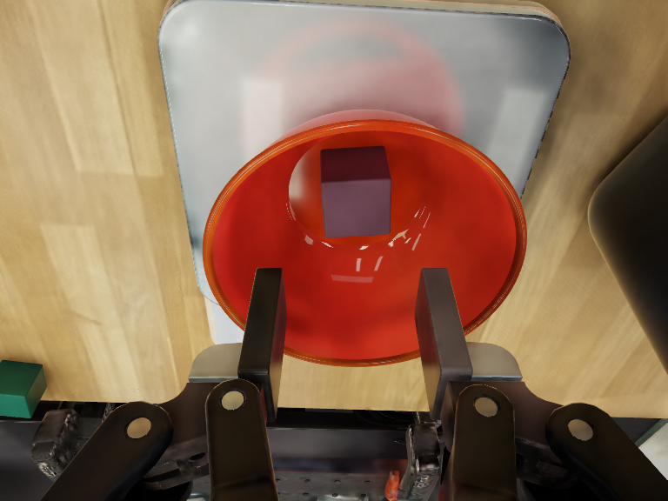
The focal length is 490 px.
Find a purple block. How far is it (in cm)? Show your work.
Location: (368, 176)
Endpoints: (354, 147), (359, 236)
Size in pixels = √((359 − 354)² + (236 − 147)²) = 89 px
Actual size ≈ 3.5 cm
Depth = focal length × actual size / size in pixels = 490 × 3.5 / 89 = 19.3 cm
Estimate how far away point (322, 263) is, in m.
0.225
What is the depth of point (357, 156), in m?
0.188
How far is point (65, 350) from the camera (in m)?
0.318
